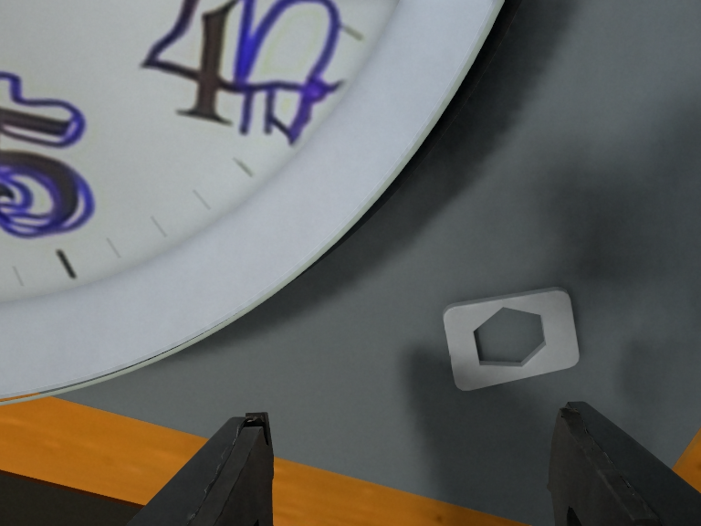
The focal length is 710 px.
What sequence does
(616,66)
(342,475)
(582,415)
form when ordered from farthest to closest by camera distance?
(342,475)
(616,66)
(582,415)

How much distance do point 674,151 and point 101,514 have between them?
1456mm

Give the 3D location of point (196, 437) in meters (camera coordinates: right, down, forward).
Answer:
(-0.040, 0.046, 0.189)

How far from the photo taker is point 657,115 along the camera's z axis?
146 millimetres

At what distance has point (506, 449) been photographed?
18.6 centimetres

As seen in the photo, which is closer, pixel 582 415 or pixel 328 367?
pixel 582 415

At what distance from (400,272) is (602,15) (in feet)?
0.224

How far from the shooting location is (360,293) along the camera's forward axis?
166 millimetres

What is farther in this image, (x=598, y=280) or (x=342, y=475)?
(x=342, y=475)

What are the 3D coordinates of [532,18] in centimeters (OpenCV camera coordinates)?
(3.6, -4.8, 13.8)

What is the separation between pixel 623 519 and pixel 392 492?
136 millimetres

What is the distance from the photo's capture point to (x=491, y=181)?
0.153 meters

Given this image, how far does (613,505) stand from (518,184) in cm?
9.4

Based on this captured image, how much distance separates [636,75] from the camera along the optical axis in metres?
0.142

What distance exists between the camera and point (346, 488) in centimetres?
19.5

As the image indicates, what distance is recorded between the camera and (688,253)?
15.9cm

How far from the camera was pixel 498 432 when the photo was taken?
7.21 inches
